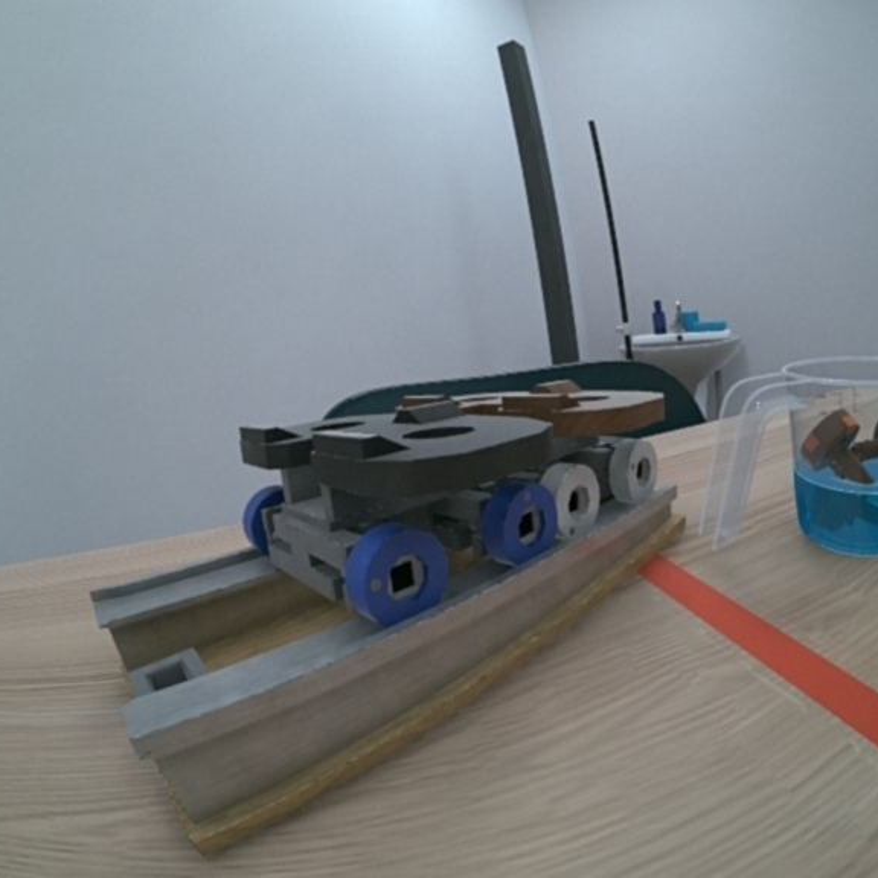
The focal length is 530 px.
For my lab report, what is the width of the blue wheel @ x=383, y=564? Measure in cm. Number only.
3.3

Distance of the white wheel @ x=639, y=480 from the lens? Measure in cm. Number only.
25.4

